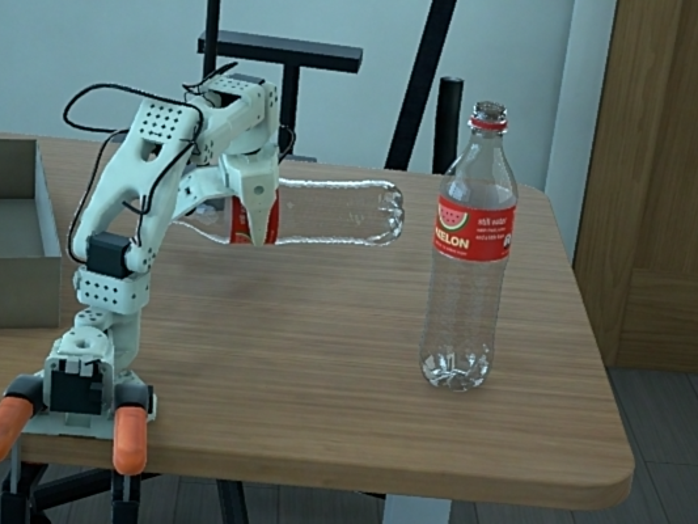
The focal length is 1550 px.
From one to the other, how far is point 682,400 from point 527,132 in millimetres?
607

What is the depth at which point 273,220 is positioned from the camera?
1.47 metres

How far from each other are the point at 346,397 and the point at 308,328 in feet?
0.44

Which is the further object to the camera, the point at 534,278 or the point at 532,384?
the point at 534,278

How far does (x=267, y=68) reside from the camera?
288.3 centimetres

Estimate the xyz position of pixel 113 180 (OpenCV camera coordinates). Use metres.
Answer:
(-0.187, -0.065, 1.229)

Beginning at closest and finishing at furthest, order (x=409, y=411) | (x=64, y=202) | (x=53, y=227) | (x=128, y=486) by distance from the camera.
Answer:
(x=128, y=486) < (x=409, y=411) < (x=53, y=227) < (x=64, y=202)

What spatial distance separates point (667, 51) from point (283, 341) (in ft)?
5.52

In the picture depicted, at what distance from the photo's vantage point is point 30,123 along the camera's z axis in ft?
9.55

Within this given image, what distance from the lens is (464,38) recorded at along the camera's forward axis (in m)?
2.87

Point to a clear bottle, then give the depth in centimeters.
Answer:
(356,202), 148.7 centimeters

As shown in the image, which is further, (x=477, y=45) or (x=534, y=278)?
(x=477, y=45)

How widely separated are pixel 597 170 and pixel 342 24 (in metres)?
0.56

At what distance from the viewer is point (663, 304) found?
3.05m

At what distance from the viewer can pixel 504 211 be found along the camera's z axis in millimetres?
1245

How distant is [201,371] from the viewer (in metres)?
1.30

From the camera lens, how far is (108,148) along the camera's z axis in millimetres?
1798

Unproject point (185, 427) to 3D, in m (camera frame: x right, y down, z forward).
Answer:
(-0.128, 0.130, 1.209)
